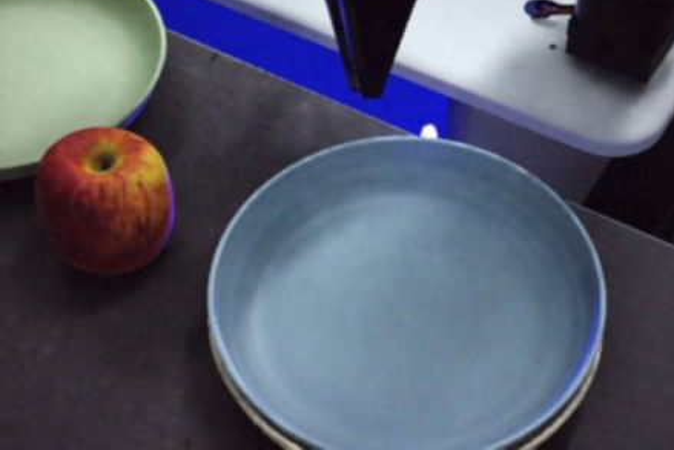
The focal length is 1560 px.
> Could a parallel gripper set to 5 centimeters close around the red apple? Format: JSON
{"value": false}
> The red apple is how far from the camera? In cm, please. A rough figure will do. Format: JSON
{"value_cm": 78}
